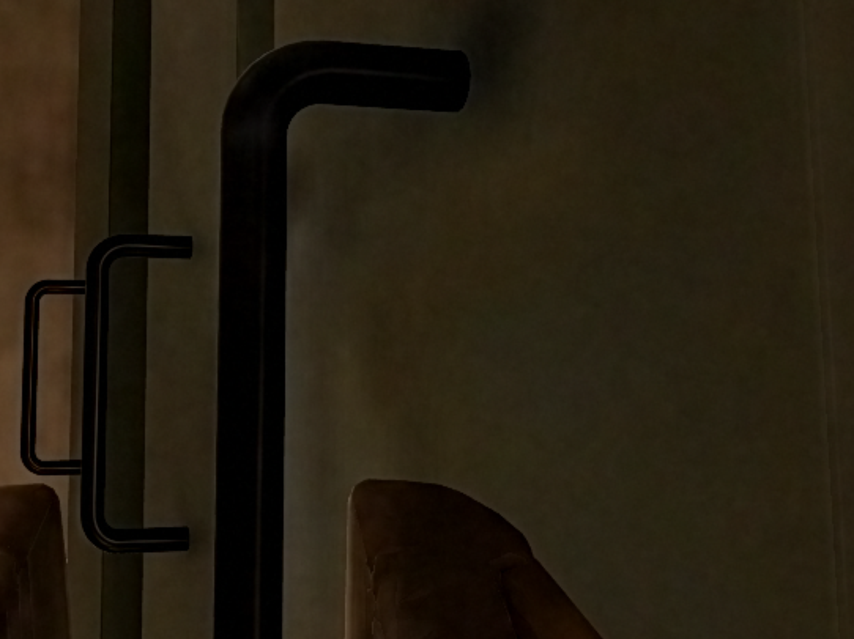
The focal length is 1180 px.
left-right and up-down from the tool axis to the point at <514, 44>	right 0.031 metres; up 0.048 metres
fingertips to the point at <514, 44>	0.061 metres
